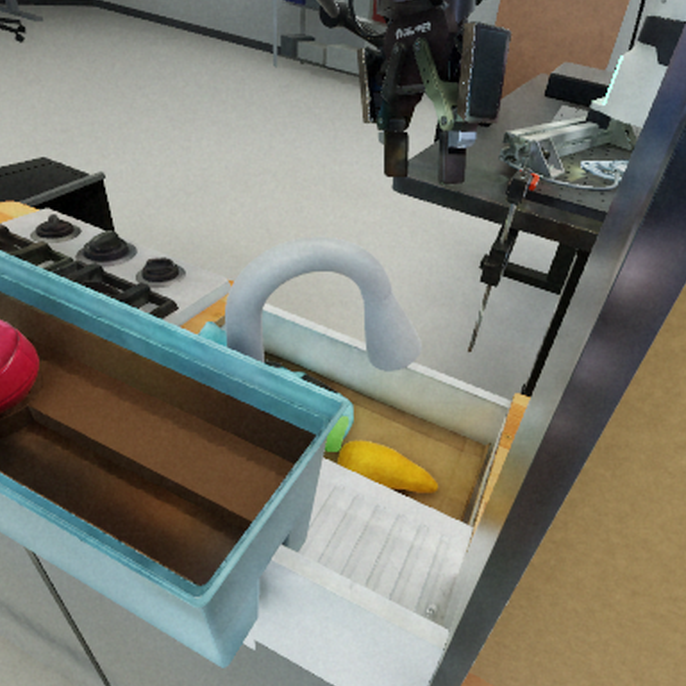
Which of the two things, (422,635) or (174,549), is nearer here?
(422,635)

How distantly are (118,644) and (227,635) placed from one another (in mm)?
347

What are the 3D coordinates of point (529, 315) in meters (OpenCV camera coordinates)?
(0.654, -0.100, 1.534)

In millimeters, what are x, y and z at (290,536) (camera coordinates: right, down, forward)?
(-23, 99, 272)

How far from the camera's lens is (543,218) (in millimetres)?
493

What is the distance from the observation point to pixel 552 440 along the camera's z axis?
11.9 cm

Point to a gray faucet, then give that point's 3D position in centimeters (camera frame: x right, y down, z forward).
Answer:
(383,329), at (2.9, -1.0, 29.9)

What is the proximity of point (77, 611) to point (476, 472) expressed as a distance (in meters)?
0.395

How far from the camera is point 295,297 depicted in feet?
5.045

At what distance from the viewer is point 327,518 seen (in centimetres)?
37.9

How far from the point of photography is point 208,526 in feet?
0.855

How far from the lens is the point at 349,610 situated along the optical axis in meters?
0.246

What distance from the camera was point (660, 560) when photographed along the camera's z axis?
0.170 meters

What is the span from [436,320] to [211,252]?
81.5 cm

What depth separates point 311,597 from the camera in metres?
0.258

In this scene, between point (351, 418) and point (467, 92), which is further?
point (351, 418)

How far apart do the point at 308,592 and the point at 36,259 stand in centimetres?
49.7

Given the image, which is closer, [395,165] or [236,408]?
[236,408]
